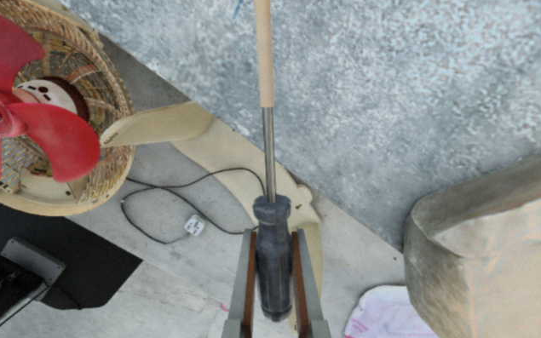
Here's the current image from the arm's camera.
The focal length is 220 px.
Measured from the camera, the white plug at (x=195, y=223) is 56.2 centimetres away.
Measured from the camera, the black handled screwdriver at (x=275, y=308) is 11.9 centimetres away.
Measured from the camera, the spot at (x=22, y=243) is 67.3 centimetres away.
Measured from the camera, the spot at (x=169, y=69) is 13.4 centimetres away.
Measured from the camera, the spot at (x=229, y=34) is 12.9 centimetres away.
